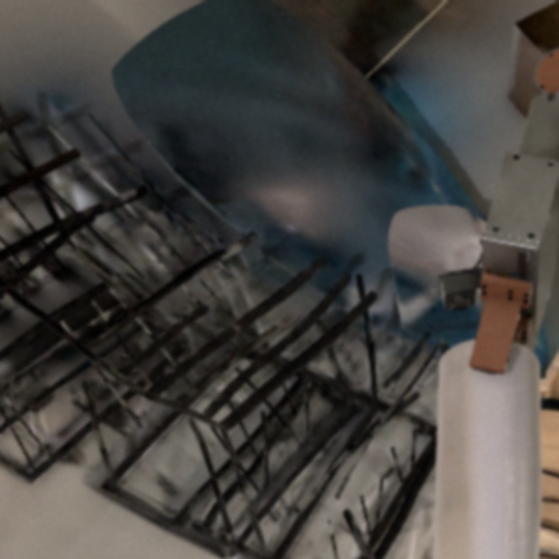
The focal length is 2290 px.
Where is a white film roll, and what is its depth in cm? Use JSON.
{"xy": [496, 447], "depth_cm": 167.5}
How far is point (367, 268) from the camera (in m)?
2.074
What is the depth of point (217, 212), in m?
2.145
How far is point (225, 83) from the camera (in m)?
2.140
